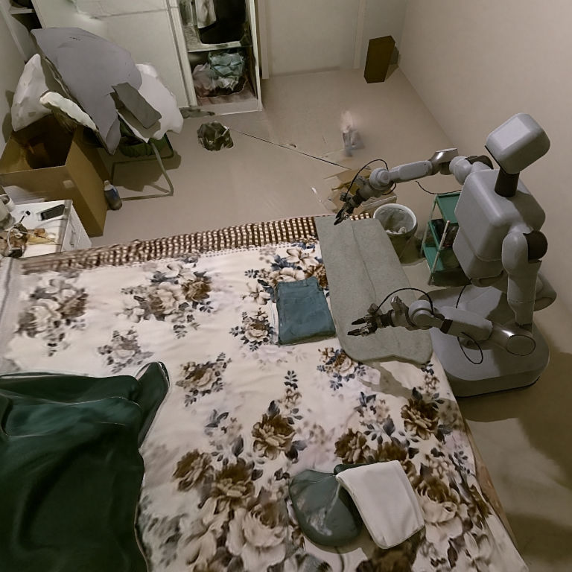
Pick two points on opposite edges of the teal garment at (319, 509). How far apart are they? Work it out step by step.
Physical size: about 18.6 cm
Edges: (297, 520), (347, 496)
Apparent size = sqrt((347 - 297)^2 + (520 - 496)^2) = 55 px
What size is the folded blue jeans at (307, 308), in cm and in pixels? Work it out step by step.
Physical size: about 23.3 cm
Edges: (277, 314), (328, 305)
Apparent size = sqrt((328 - 277)^2 + (314 - 305)^2) = 52 px
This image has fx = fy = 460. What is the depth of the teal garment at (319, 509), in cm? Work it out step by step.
Distance = focal length * physical size / apparent size = 460 * 18.6 / 55 = 155.6 cm
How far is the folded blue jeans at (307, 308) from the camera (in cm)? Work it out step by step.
Distance = focal length * physical size / apparent size = 460 * 23.3 / 52 = 206.1 cm
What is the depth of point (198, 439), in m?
1.774
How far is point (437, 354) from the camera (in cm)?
229.3
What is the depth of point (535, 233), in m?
1.534
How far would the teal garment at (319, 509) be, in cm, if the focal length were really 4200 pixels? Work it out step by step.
Distance = focal length * physical size / apparent size = 4200 * 18.6 / 55 = 1420.4 cm
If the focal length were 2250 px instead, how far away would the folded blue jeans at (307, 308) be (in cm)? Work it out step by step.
Distance = focal length * physical size / apparent size = 2250 * 23.3 / 52 = 1008.2 cm
